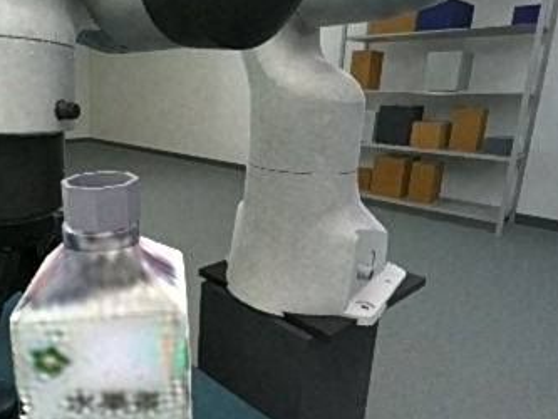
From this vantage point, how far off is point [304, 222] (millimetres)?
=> 423 millimetres
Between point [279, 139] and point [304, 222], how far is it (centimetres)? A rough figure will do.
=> 8 centimetres
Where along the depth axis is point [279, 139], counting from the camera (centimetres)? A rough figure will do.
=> 41 centimetres
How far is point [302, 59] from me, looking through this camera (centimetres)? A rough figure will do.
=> 41 centimetres
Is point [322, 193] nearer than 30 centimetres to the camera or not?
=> No
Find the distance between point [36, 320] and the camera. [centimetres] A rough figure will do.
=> 11 centimetres
